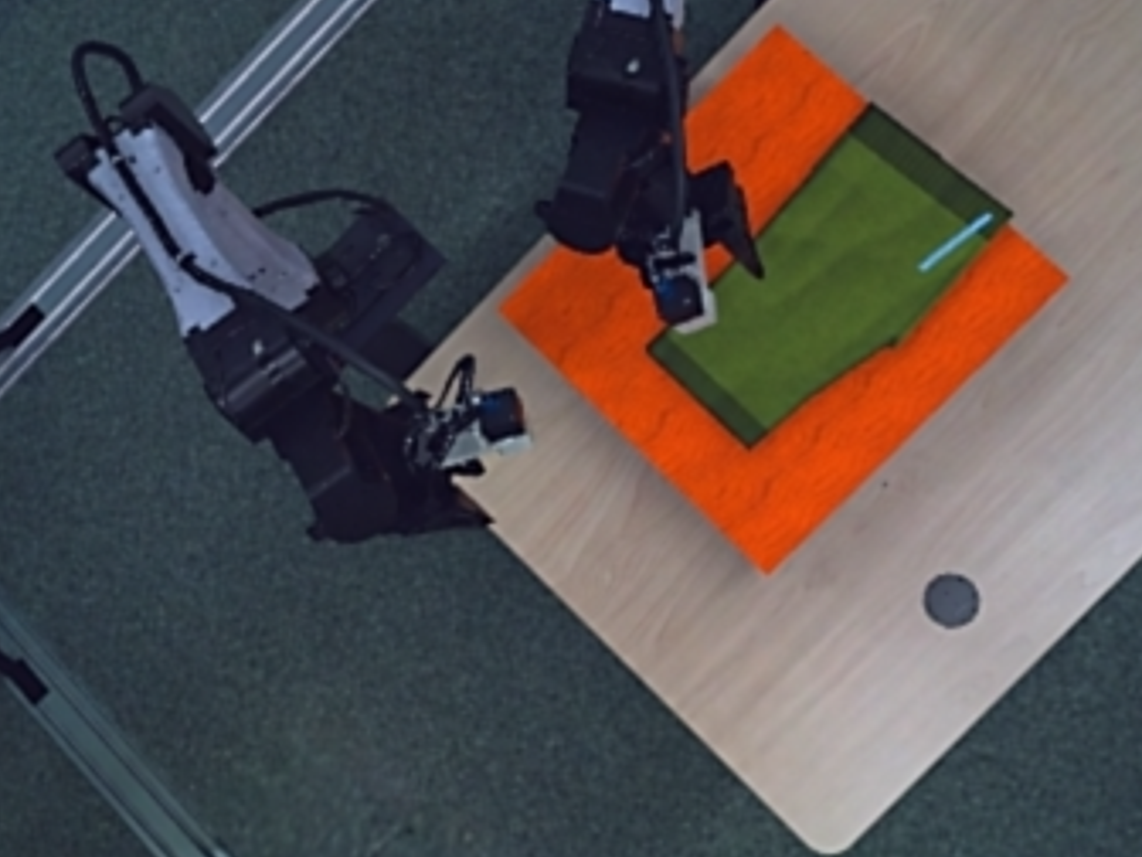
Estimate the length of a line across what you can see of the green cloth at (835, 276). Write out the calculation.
Actual span ≈ 29.6 cm
Endpoints: (710, 413), (942, 160)
Span in pixels = sqrt((942 - 710)^2 + (413 - 160)^2) = 343 px
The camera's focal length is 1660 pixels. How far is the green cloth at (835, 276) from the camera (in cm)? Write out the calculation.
Depth = focal length * actual span / span in pixels = 1660 * 29.6 / 343 = 143.3 cm
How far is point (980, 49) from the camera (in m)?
1.54
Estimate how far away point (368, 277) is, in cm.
163.4
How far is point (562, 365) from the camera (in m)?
1.50
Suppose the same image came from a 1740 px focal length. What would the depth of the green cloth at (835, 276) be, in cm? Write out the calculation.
Depth = focal length * actual span / span in pixels = 1740 * 29.6 / 343 = 150.2 cm
